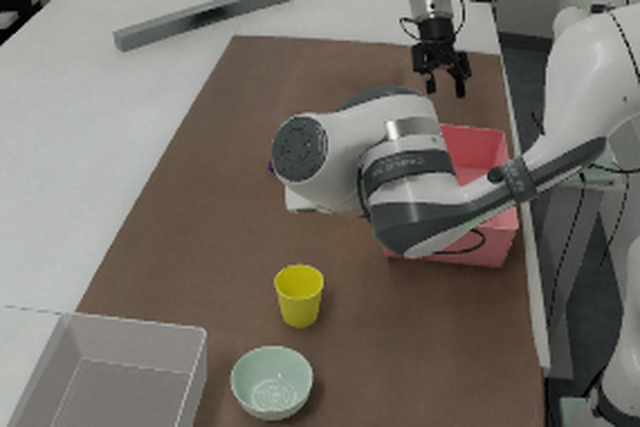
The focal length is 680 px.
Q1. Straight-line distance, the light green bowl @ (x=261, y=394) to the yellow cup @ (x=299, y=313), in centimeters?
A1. 14.9 cm

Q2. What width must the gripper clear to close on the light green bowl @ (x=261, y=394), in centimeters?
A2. 12.0 cm

